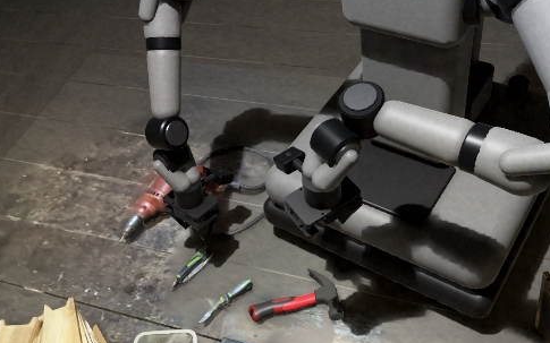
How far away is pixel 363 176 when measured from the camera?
1.124 m

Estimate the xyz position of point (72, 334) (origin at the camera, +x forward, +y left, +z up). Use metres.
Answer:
(1.085, 0.375, -0.302)

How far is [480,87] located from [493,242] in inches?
12.18

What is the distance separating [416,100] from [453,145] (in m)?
0.296

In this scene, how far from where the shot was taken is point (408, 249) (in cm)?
104.0

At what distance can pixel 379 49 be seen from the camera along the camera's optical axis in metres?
0.977

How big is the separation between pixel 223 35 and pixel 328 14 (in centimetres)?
33.5

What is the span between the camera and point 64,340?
1.079 m

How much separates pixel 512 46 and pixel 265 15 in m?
0.753

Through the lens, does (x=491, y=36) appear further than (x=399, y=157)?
Yes

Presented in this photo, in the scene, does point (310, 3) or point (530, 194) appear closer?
point (530, 194)

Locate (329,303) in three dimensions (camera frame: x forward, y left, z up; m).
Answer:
(1.164, -0.107, -0.261)

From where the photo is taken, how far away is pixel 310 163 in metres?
0.851

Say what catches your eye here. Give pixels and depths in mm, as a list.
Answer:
- plastic nail tub (153, 340): 1131 mm

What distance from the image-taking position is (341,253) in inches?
46.06

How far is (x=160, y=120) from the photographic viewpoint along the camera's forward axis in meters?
1.070

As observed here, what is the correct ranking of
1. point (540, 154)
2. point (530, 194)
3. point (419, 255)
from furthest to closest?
point (419, 255)
point (530, 194)
point (540, 154)

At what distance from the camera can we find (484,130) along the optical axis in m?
0.717
